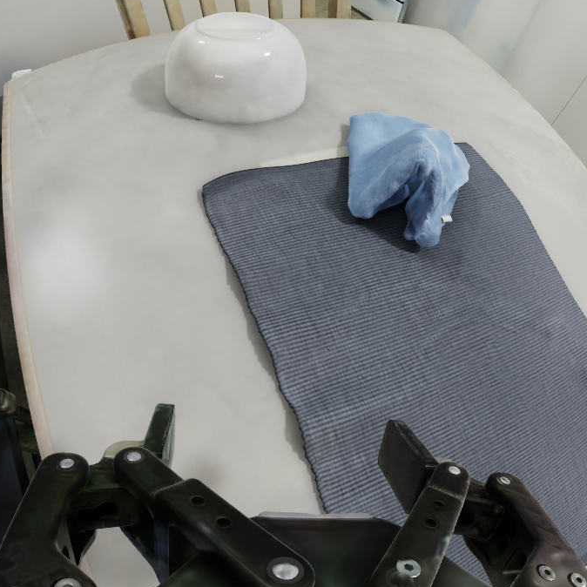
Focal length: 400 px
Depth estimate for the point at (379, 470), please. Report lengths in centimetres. 23.3 centimetres
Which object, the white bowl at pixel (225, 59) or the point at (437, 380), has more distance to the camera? The white bowl at pixel (225, 59)
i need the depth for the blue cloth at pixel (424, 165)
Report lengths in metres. 0.276 metres
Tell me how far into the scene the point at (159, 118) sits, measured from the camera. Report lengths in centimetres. 36.9 centimetres
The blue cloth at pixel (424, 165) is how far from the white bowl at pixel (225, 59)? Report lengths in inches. 7.8 inches
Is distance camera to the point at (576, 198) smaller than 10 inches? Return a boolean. False
